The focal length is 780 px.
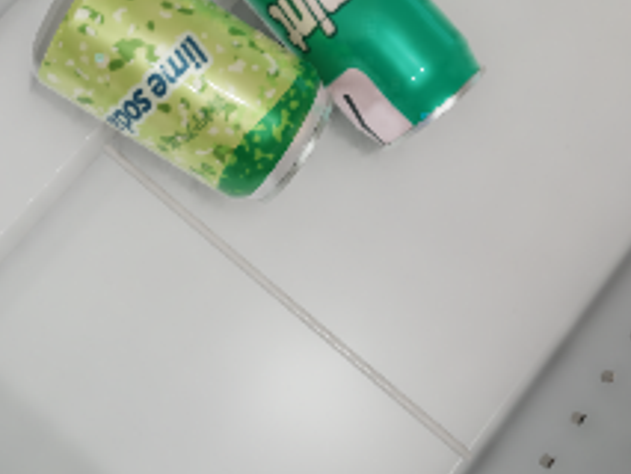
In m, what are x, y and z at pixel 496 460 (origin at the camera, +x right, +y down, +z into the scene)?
(0.072, 0.091, 0.353)

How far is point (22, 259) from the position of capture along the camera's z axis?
33.4cm

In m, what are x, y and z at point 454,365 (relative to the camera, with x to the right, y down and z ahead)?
(0.058, 0.055, 0.367)

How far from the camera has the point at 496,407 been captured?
368mm

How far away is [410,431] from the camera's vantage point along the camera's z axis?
36.0 cm

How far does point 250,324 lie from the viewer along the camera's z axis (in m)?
0.351

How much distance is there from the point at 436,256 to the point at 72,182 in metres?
0.169

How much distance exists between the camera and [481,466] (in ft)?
1.170

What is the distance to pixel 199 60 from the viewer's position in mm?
285

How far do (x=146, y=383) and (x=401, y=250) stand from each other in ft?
0.423

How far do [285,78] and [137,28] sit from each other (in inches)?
2.37

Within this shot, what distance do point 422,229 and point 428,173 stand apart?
0.026 metres

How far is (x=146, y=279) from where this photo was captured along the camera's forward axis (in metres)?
0.344

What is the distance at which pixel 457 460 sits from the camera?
36.3cm
